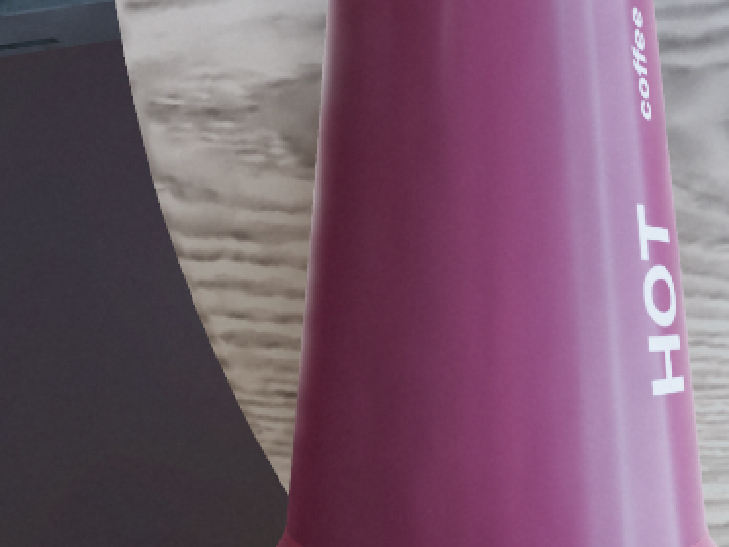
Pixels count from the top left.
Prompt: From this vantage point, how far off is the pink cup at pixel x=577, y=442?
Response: Close to 13.4 cm.

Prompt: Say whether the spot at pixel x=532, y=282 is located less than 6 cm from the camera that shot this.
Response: no

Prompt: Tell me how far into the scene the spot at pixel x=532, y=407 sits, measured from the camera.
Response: Around 13.4 cm.

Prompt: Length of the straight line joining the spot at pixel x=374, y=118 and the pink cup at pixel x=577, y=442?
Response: Just about 6.3 cm.

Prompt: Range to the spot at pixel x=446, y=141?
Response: It's roughly 14.2 cm from the lens.

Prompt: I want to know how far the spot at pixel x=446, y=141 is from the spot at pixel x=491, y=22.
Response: They're about 2.1 cm apart.

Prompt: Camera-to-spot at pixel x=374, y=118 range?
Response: Depth: 15.0 cm.

